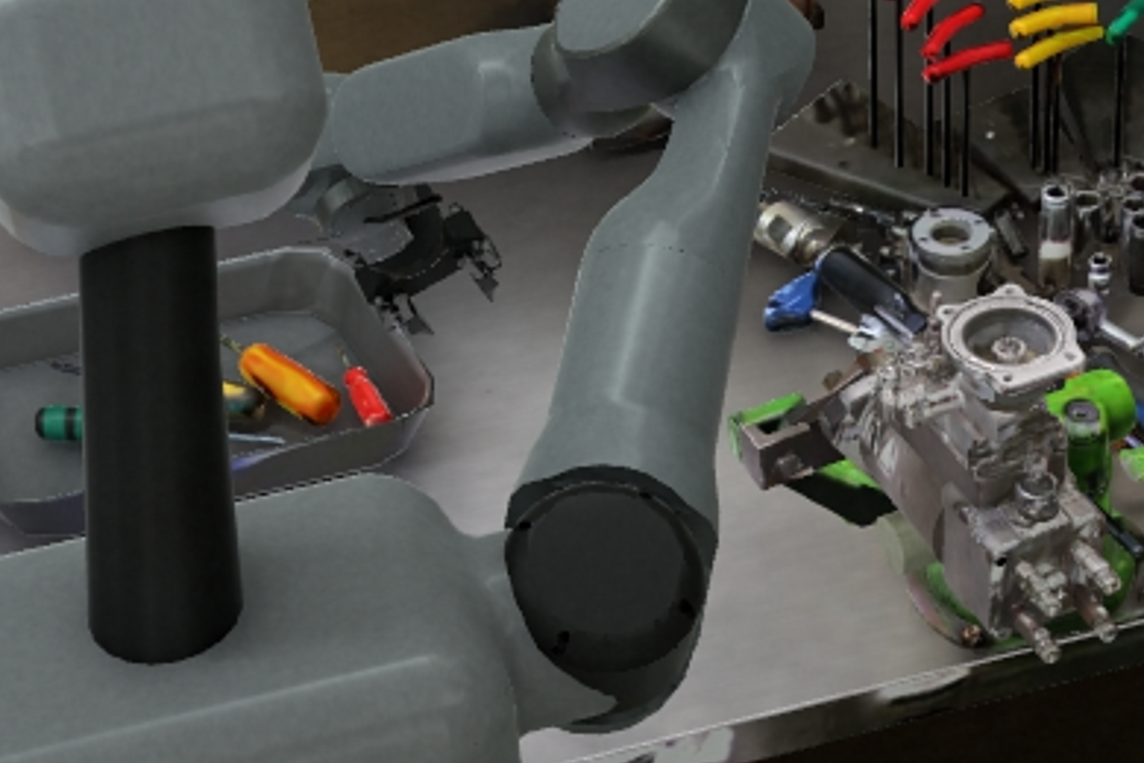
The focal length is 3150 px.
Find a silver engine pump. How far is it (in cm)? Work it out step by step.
Location: (966, 377)
Opposite edges: (937, 291), (991, 633)
Span in the image = sqrt((991 - 937)^2 + (633 - 291)^2) = 346 px
True span ≈ 20.1 cm
Depth = focal length * true span / span in the image = 3150 * 20.1 / 346 = 183.0 cm
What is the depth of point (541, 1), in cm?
272.1
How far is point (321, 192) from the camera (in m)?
1.983
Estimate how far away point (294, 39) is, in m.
1.315
